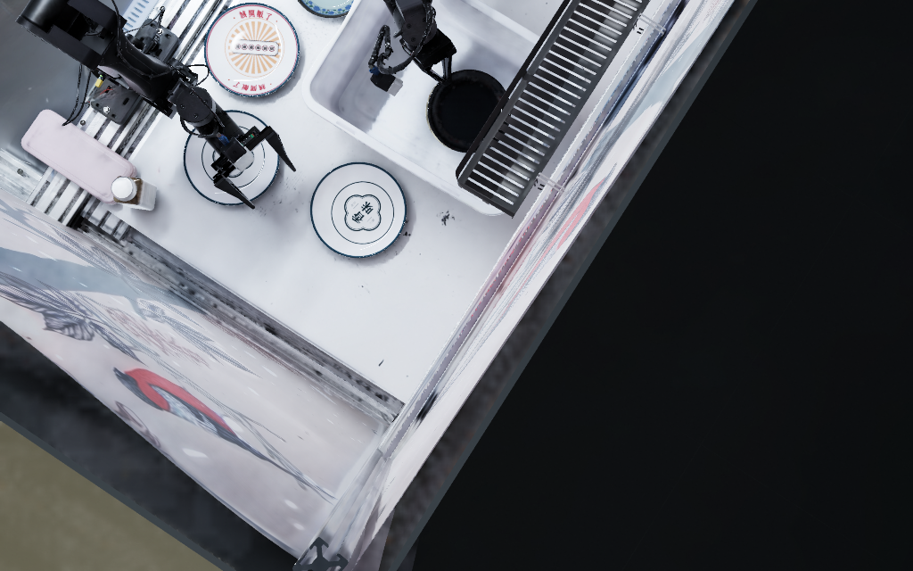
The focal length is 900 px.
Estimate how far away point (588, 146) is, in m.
1.269
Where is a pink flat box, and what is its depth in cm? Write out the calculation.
Position in the image: (86, 166)
Edges: (65, 177), (92, 137)
Size in the image = sqrt((92 - 65)^2 + (177 - 137)^2) = 48 px
True size: about 8.9 cm
Distance = focal length * true size / size in the image = 900 * 8.9 / 48 = 166.9 cm
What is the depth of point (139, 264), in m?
1.731
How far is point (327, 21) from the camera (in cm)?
169.7
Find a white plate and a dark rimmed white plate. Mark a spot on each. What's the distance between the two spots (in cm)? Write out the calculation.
White plate: pixel (249, 31), depth: about 169.0 cm
Dark rimmed white plate: pixel (365, 199), depth: about 167.8 cm
Difference across the image: about 38.6 cm
Depth difference = 169.0 - 167.8 = 1.2 cm
Straight-line distance = sqrt(difference across the image^2 + depth difference^2) = sqrt(38.6^2 + 1.2^2) = 38.6 cm
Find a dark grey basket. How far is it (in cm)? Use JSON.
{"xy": [523, 70], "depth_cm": 134.4}
